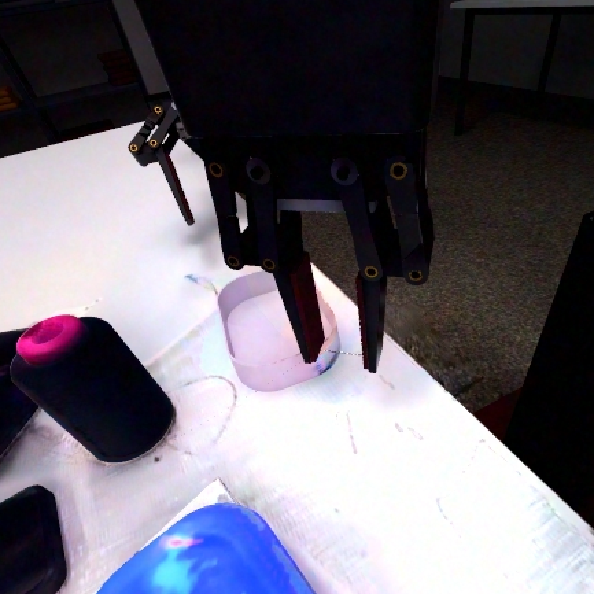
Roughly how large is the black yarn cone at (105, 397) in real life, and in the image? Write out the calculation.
Real size ≈ 11.3 cm
Edges: (32, 325), (153, 445)
Size in the image = √((153 − 32)² + (445 − 325)²) = 170 px
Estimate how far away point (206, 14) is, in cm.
11.0
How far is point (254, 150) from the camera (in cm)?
14.9
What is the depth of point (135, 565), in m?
0.180
